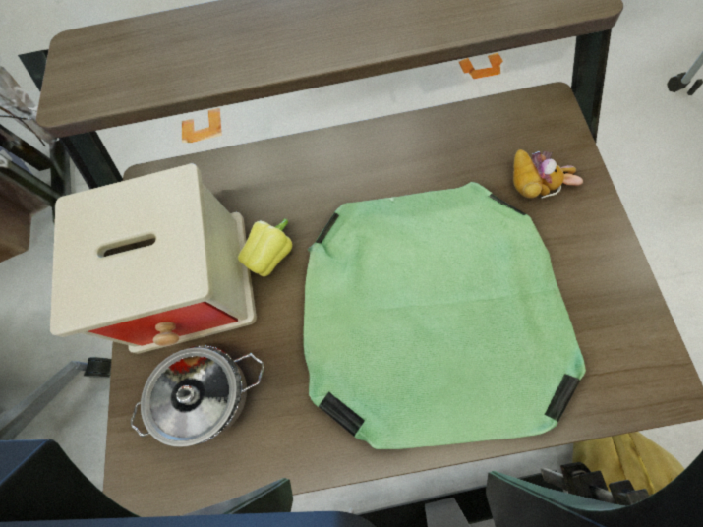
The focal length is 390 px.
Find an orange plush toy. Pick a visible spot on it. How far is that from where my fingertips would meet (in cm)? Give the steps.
Where the fingertips would meet: at (389, 484), depth ≈ 14.8 cm
Orange plush toy: at (534, 182), depth ≈ 46.0 cm
Forward = object depth - fingertip depth = 46.0 - 14.8 = 31.2 cm
Right of the fingertips ≈ 17.5 cm
Down from the fingertips ≈ -20.0 cm
Distance = √(forward² + right² + down²) = √(31.2² + 17.5² + (-20.0)²) = 41.0 cm
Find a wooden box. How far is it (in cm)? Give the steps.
Position in the image: (112, 270)
Edges: (123, 180), (164, 346)
Size in pixels = √((164 - 123)² + (346 - 180)²) = 171 px
Physical size ≈ 17.4 cm
Distance = focal length × physical size / size in pixels = 390 × 17.4 / 171 = 39.7 cm
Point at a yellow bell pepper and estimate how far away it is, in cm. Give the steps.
Position in the image: (261, 262)
Edges: (255, 272), (278, 224)
Size in pixels = √((278 - 255)² + (272 - 224)²) = 53 px
Physical size ≈ 6.5 cm
Distance = focal length × physical size / size in pixels = 390 × 6.5 / 53 = 47.8 cm
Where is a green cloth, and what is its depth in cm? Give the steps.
Position in the image: (484, 335)
Edges: (304, 332), (563, 301)
Size in pixels = √((563 - 304)² + (332 - 301)²) = 261 px
Physical size ≈ 29.2 cm
Distance = focal length × physical size / size in pixels = 390 × 29.2 / 261 = 43.6 cm
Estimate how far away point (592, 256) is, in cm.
45.2
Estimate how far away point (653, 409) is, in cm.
39.4
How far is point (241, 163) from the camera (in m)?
0.534
